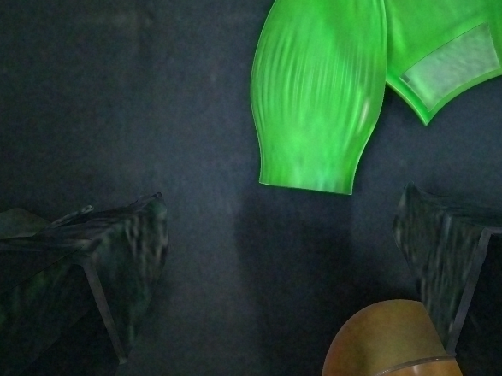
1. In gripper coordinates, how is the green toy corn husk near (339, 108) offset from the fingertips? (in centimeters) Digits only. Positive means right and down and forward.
(1.4, -1.5, 1.9)
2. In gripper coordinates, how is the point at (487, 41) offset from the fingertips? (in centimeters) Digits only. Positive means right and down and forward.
(4.8, -2.9, 2.6)
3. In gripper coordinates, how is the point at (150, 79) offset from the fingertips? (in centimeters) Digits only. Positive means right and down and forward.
(-3.6, -1.7, 3.7)
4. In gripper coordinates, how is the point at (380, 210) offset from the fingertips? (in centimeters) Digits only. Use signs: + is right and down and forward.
(2.8, 1.5, 1.9)
